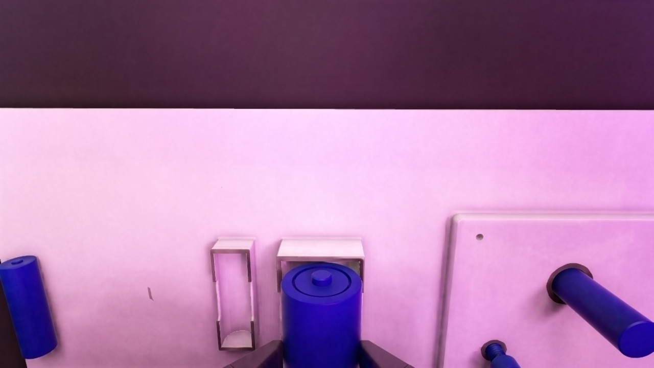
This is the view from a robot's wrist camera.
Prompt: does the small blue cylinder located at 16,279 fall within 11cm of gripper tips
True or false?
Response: false

